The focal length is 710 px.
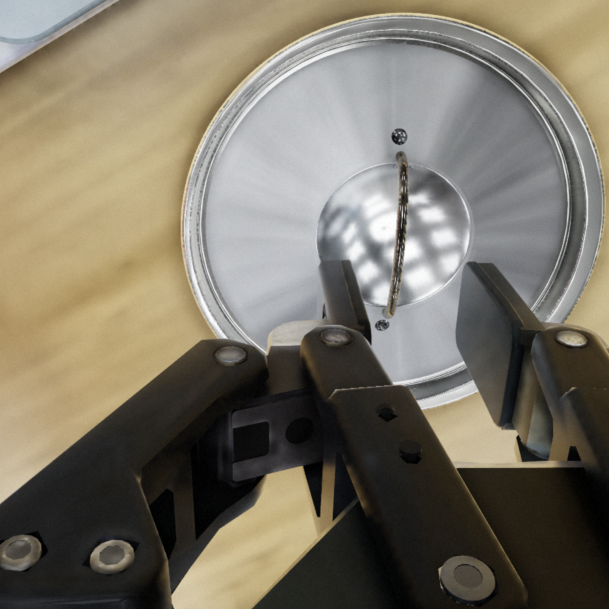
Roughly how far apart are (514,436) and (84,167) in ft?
0.539

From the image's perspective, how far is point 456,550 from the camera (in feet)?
0.243

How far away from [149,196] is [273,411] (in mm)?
107

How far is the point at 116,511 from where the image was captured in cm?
8.4

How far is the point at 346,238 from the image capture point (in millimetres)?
207

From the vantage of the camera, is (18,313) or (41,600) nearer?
(41,600)

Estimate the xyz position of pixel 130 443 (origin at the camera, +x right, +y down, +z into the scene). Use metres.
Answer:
(-0.023, 0.019, 0.096)

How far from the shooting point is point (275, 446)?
0.397 feet

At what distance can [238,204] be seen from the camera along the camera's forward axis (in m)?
0.200

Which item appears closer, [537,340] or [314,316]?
[537,340]

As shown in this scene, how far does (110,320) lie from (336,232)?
0.077 m

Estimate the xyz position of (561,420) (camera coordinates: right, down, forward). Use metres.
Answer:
(0.038, 0.017, 0.107)

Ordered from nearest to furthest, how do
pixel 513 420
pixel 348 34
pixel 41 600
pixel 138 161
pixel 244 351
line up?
pixel 41 600, pixel 244 351, pixel 513 420, pixel 348 34, pixel 138 161

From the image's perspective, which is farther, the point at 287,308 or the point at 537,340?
the point at 287,308

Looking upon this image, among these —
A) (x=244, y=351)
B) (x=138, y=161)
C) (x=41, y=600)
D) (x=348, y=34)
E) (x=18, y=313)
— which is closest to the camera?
(x=41, y=600)

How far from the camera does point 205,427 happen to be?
10.6 centimetres

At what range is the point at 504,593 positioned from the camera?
0.069 m

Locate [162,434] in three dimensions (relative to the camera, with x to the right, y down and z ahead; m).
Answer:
(-0.019, 0.018, 0.098)

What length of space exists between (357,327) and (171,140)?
9.4 centimetres

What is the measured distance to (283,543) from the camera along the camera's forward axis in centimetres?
26.4

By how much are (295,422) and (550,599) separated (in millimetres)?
52

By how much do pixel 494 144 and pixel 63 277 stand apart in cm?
13.2

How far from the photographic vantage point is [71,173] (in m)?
0.200
